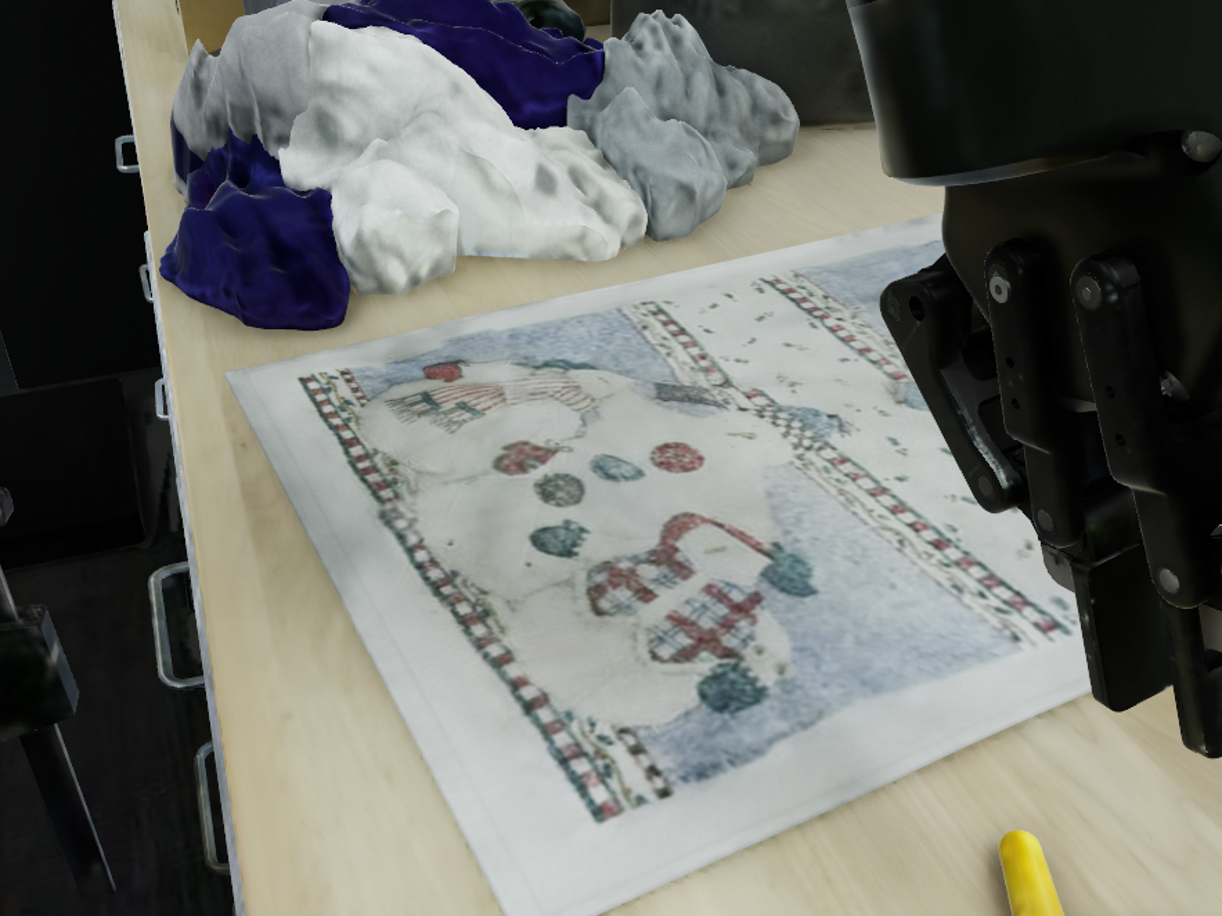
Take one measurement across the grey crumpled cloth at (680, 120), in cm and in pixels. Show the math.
True size ~ 11.9 cm
Edge pixels: (615, 37), (734, 188)
Apparent size = sqrt((734 - 615)**2 + (188 - 37)**2) = 192 px
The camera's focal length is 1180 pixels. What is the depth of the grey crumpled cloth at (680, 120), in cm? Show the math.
Distance = focal length * true size / apparent size = 1180 * 11.9 / 192 = 73.1 cm
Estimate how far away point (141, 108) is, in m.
0.93
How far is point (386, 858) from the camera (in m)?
0.34
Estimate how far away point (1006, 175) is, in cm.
19.4
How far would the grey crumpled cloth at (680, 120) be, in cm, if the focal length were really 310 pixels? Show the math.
Distance = focal length * true size / apparent size = 310 * 11.9 / 192 = 19.2 cm
